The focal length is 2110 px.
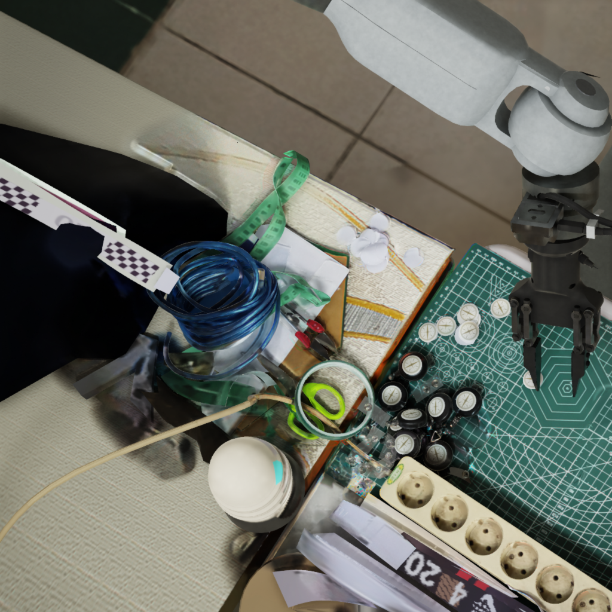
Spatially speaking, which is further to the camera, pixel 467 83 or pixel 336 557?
pixel 336 557

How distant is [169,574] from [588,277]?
0.807 meters

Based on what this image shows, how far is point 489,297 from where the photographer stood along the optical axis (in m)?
2.295

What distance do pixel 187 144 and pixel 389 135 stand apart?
32.85 inches

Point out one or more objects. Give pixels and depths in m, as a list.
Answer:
- round black keychain [465, 407]: 2.246 m
- blue cable coil [205, 316]: 2.294 m
- green tape measure [271, 232]: 2.356 m
- printed strips [387, 525]: 2.214 m
- white domed cylinder [262, 502]: 2.181 m
- cream power strip [495, 549]: 2.185 m

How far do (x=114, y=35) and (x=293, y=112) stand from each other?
349 mm

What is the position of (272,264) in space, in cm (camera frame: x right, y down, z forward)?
(-3.7, -4.6, 235.3)

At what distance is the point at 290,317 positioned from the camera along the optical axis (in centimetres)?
231.8

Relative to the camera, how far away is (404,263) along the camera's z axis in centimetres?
231.5

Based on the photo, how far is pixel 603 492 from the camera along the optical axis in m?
2.195

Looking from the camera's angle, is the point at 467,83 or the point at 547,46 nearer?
the point at 467,83

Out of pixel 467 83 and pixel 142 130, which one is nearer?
pixel 467 83

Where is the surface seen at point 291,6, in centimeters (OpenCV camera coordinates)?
(-2.3, -47.4, 334.4)

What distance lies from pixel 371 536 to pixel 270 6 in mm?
1355

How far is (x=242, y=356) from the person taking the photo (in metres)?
2.327

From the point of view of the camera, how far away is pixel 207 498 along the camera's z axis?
2.289 meters

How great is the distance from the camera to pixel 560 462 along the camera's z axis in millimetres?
2217

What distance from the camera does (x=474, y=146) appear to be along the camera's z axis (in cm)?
318.3
